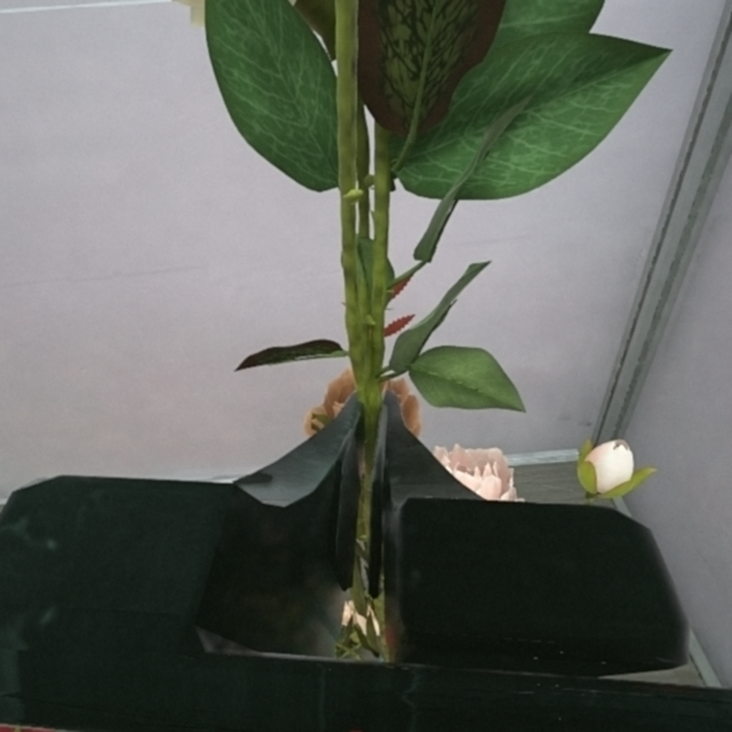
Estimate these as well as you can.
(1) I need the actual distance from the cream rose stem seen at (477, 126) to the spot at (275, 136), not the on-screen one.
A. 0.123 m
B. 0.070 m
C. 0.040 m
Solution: C.
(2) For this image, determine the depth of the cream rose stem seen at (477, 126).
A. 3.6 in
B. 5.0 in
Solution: A.
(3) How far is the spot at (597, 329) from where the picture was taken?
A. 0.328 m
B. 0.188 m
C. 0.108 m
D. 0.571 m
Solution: D.
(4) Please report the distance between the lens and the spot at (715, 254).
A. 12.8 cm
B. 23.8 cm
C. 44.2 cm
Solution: C.
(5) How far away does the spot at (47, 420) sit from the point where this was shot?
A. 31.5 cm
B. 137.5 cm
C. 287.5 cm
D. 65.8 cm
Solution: D.
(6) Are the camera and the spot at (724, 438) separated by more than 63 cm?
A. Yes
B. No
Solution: B.
